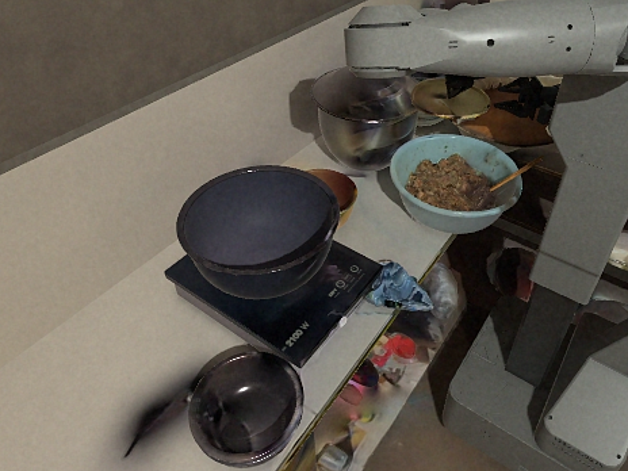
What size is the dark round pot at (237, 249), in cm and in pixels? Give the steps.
True size ≈ 31.1 cm
Opposite edges: (176, 232), (335, 232)
Size in the image = 335 - 176 = 159 px
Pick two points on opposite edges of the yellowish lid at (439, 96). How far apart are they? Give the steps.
True size ≈ 20.3 cm
Opposite edges: (411, 91), (488, 107)
Size in the image = √((488 - 411)² + (107 - 91)²) = 79 px
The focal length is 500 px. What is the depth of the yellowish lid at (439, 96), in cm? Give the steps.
Distance = focal length × true size / size in the image = 500 × 20.3 / 79 = 128.5 cm
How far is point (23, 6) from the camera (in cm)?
80.7
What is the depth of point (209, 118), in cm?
122.5
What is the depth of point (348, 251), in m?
1.154
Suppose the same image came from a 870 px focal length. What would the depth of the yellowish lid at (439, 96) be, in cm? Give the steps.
Distance = focal length × true size / size in the image = 870 × 20.3 / 79 = 223.6 cm
